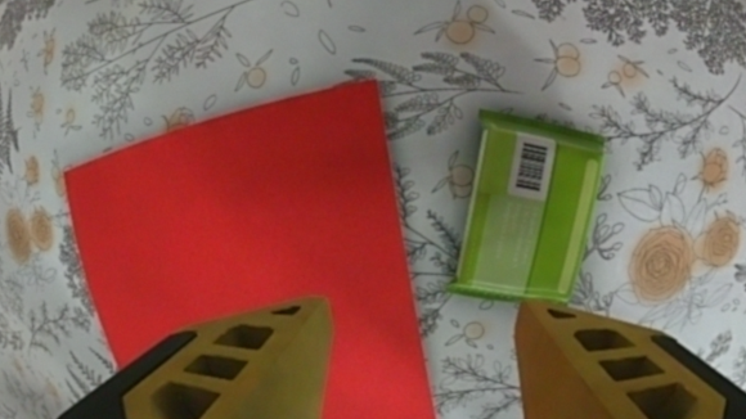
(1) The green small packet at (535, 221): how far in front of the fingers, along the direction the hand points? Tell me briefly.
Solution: About 1.9 in, forward only.
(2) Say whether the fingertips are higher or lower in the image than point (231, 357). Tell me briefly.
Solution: The fingertips are higher in the image.
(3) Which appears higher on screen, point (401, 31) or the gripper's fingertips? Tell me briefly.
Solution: Point (401, 31) is higher in the image.
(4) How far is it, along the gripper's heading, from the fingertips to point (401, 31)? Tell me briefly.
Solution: 3.7 in ahead.
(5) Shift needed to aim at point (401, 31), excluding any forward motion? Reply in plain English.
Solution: Needs 0.4 in to the left and 2.4 in up to point at point (401, 31).
